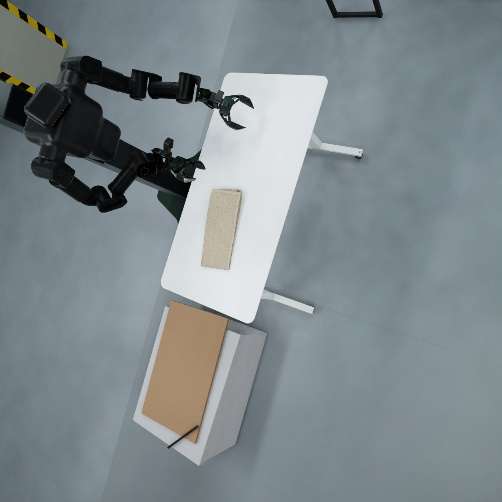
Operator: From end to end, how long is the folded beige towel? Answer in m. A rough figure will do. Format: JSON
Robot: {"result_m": 0.4}
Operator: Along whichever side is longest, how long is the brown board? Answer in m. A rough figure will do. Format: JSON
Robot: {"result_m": 0.7}
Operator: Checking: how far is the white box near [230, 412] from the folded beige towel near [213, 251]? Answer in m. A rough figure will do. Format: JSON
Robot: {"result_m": 1.1}
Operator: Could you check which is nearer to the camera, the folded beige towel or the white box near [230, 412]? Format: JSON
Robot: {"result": "folded beige towel"}
